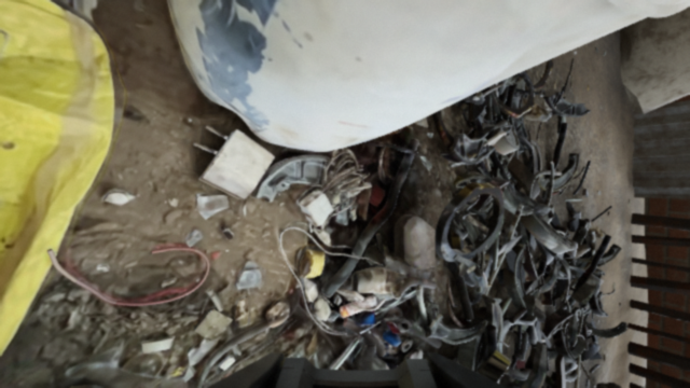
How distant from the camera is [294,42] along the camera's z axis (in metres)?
0.132

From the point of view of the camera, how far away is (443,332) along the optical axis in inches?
16.99

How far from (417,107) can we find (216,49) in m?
0.141

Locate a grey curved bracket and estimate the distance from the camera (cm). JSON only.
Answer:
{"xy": [306, 171], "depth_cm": 32.0}

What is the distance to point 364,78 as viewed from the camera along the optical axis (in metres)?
0.143

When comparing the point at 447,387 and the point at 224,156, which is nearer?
the point at 447,387

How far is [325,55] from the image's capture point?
0.133m

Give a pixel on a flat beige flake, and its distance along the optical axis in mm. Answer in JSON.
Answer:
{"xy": [210, 323], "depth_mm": 293}

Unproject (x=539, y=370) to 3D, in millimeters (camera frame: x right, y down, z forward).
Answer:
(394, 357, 542)

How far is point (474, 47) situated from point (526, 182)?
23.22 inches

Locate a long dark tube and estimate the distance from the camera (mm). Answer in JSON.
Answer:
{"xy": [395, 189], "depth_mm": 408}

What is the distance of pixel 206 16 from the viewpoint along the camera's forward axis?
0.516 ft

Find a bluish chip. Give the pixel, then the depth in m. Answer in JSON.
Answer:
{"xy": [253, 274], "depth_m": 0.314}

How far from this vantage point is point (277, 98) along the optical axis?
194 mm

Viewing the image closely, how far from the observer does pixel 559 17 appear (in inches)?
3.68

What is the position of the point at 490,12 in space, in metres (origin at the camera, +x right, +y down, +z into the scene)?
(0.050, -0.062, 0.092)

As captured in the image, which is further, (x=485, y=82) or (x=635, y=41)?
(x=635, y=41)

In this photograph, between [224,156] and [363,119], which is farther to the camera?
[224,156]

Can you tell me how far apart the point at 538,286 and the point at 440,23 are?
0.707m

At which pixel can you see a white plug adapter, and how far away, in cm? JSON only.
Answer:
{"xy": [242, 168], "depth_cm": 27.9}

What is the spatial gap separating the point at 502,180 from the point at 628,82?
1.319m

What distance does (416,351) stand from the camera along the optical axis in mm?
416
